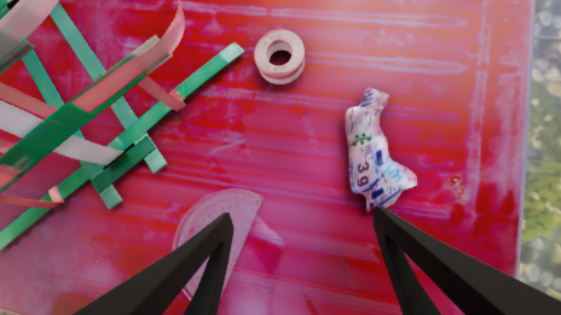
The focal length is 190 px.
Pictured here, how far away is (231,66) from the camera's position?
0.179 m

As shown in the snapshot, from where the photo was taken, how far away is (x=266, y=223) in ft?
0.540

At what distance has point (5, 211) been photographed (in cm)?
20.1

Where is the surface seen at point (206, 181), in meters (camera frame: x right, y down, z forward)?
(-0.065, 0.021, 0.175)

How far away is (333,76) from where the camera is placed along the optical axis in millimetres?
165

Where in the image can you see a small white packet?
(365, 152)

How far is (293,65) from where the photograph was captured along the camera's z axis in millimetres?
156

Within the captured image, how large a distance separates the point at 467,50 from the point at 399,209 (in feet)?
0.472

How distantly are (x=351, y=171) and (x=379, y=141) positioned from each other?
31mm

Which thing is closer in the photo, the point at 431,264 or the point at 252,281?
the point at 431,264

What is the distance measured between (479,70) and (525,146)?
69mm

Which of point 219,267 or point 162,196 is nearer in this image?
point 219,267

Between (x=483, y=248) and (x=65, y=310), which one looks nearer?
(x=483, y=248)

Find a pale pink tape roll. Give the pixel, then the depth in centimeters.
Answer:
(285,71), 15.7 centimeters

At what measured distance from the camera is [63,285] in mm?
187

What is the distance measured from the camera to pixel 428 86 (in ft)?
0.502

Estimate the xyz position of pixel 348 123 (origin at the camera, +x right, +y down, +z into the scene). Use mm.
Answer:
(54, -27, 148)

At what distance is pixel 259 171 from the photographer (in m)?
0.168

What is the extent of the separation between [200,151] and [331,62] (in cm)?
14.2
